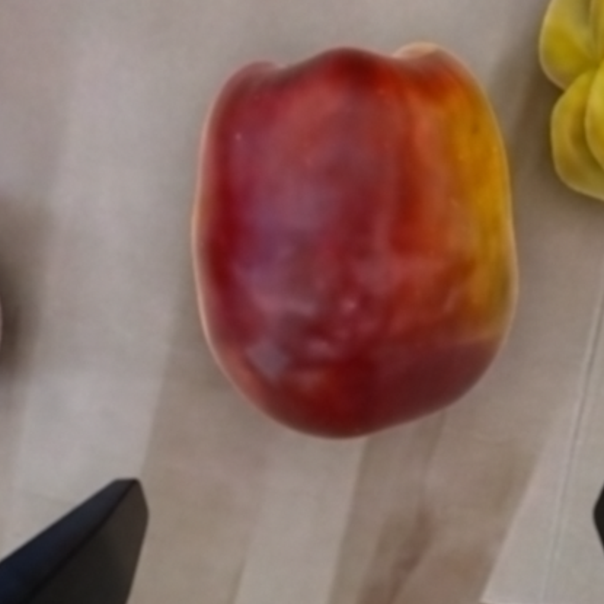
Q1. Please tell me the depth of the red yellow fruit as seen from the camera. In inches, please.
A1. The estimated depth of the red yellow fruit from the camera is 3.9 inches.

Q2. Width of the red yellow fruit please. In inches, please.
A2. The width of the red yellow fruit is 2.6 inches.

